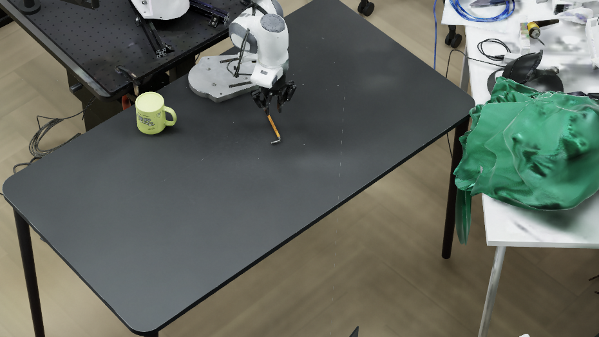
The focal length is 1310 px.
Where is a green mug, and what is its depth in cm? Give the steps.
Position in the image: (152, 111)
Opposite edges: (142, 93), (162, 130)
Size in the image = √((162 − 142)² + (130 − 93)²) = 42 px
True size ≈ 12.6 cm
Distance from the camera = focal length × true size ÷ size in the image = 1310 × 12.6 ÷ 42 = 393.0 cm
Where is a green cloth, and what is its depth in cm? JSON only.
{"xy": [534, 173], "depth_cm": 363.6}
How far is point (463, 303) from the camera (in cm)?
440.1
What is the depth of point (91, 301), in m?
4.403
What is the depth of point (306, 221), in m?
3.666
